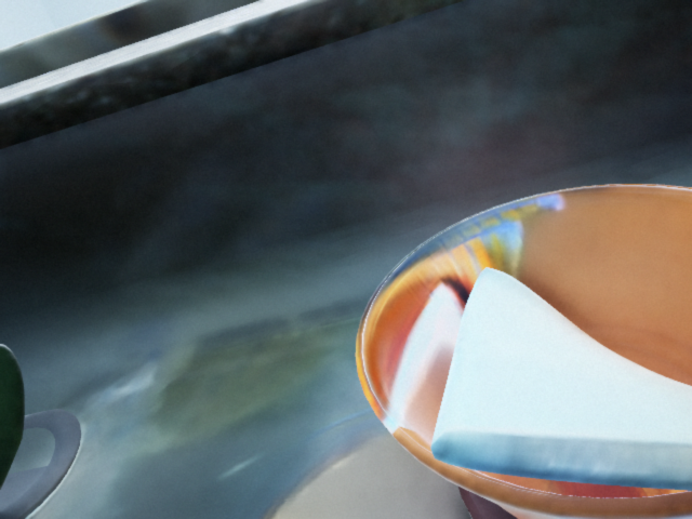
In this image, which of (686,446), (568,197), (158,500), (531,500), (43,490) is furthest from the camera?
(43,490)

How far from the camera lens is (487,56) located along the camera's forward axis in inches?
10.00

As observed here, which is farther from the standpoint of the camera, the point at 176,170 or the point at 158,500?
the point at 176,170

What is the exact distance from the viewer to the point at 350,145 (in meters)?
0.274

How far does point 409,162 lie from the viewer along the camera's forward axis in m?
0.277

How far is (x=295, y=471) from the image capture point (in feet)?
0.748

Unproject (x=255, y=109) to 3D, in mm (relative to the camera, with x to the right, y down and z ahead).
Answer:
(-44, -72, 268)

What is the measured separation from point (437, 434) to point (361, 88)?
20.5cm

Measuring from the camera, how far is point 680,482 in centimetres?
8.2

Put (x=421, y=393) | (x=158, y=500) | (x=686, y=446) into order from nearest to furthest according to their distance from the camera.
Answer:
(x=686, y=446) < (x=421, y=393) < (x=158, y=500)

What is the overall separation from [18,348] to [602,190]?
0.327 metres

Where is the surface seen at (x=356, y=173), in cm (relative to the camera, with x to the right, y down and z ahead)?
(0.5, -4.3, 28.1)

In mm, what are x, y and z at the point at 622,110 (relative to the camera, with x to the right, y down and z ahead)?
(131, -71, 263)

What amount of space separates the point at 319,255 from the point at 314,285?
0.056ft

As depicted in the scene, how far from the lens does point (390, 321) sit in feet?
0.617

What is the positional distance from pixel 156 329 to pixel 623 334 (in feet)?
0.787

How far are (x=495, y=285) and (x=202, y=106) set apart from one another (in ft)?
0.548

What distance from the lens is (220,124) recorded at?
0.892 feet

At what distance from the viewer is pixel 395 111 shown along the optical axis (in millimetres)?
266

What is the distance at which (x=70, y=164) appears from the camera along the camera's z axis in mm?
283

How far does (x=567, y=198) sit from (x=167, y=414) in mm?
213

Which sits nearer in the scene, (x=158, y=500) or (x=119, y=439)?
(x=158, y=500)

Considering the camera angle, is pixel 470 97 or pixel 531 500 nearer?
pixel 531 500
